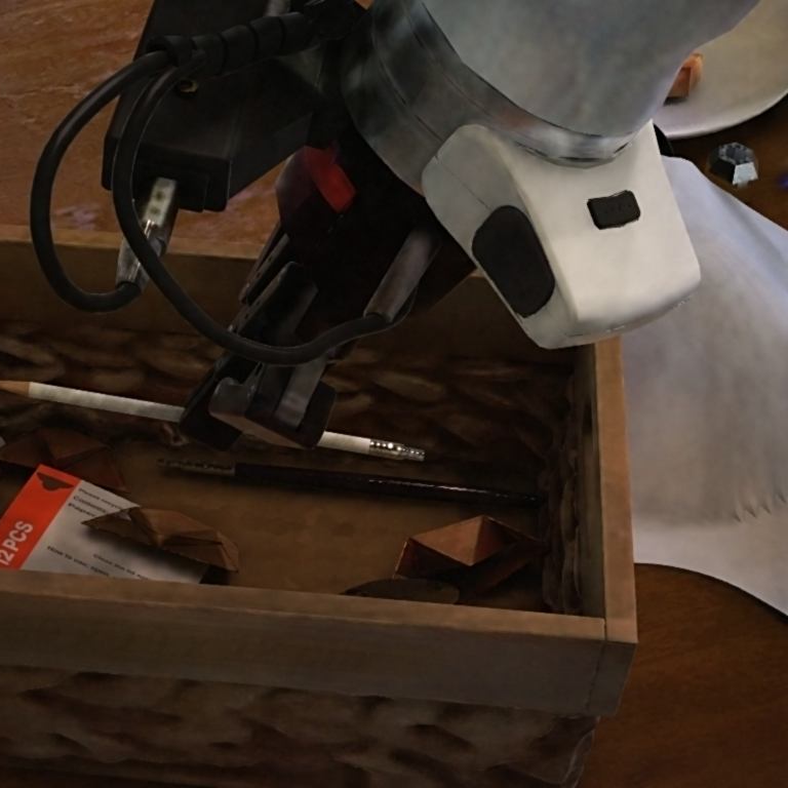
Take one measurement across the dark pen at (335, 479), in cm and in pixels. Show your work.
Actual span ≈ 17.2 cm
Endpoints: (156, 460), (543, 503)
Apparent span = √((543 − 156)² + (503 − 460)²) = 389 px
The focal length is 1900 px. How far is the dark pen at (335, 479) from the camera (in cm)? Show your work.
Depth = focal length × actual span / apparent span = 1900 × 17.2 / 389 = 84.0 cm
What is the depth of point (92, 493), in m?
0.826
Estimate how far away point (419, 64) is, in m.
0.547
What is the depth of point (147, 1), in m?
1.119
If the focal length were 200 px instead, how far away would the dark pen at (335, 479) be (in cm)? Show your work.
Depth = focal length × actual span / apparent span = 200 × 17.2 / 389 = 8.8 cm
